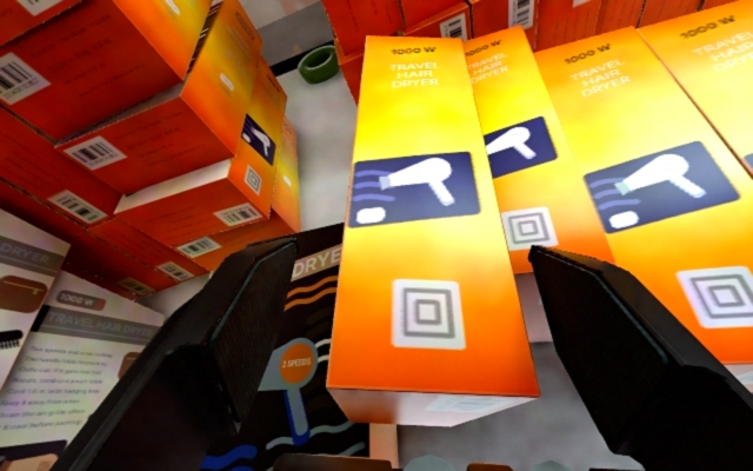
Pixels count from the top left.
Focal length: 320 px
[request] How far forward until the jaws are level with the point at (132, 137)? Measure in centimeters. Reply in plain English.
[reply] 13.7 centimetres from the fingertips.
[request] gap between jaw tips and the box at (121, 139)? Measure in centimeters. Reply in plain English.
[reply] 24.1 centimetres in a straight line.
[request] Is it the point at (181, 161) or the point at (13, 357) that's closer to the gripper fingers? Reply in plain English.
[reply] Looks like the point at (181, 161).
[request] how far left or right do the fingers have to go to be in line with the point at (132, 137)
Measure in centimeters. Reply in plain English.
[reply] 19.0 centimetres left or so.
